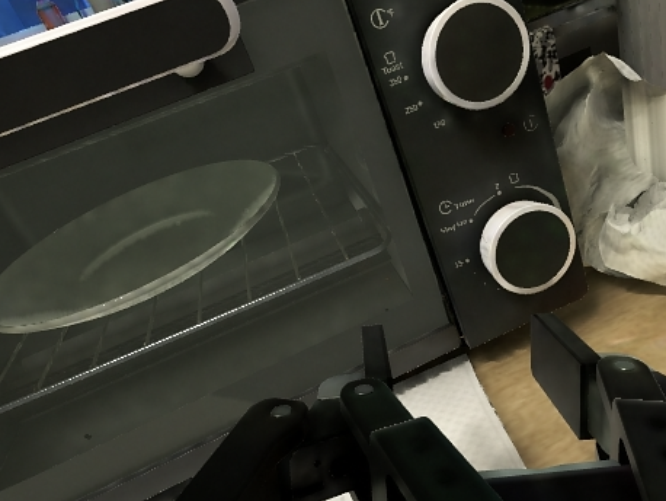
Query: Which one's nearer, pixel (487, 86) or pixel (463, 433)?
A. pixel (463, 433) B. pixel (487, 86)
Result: B. pixel (487, 86)
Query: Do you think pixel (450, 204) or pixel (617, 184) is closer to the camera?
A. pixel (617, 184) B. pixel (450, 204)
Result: B. pixel (450, 204)
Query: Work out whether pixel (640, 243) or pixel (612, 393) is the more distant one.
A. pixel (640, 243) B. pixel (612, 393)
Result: A. pixel (640, 243)
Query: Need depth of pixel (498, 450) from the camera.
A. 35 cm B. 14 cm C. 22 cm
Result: C. 22 cm
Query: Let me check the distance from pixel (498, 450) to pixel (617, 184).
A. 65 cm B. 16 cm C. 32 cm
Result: B. 16 cm
